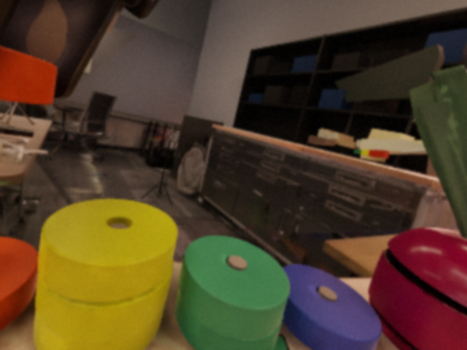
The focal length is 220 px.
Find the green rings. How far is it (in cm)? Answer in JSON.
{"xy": [206, 342], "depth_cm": 6.5}
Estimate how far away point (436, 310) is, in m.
0.076
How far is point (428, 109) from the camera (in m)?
0.094
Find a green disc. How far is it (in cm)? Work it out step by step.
Pixel: (220, 288)
Edge pixels: (180, 270), (285, 305)
Size in pixels = sqrt((285 - 180)^2 + (305 - 270)^2) = 111 px
True size ≈ 3.3 cm
Depth = focal length * true size / size in pixels = 220 * 3.3 / 111 = 6.5 cm
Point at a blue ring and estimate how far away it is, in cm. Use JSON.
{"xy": [318, 327], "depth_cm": 7.4}
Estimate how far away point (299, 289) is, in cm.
8.8
